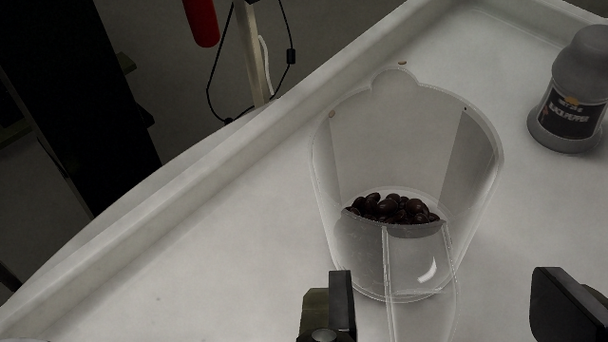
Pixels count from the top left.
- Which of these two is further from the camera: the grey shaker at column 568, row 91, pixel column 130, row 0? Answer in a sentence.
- Pixel column 130, row 0 sits farther back.
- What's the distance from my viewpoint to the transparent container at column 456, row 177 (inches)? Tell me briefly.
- 11.0 inches from the camera.
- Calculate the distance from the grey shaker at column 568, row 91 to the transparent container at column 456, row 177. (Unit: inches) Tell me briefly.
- 3.5 inches
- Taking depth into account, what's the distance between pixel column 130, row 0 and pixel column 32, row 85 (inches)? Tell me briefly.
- roughly 58.5 inches
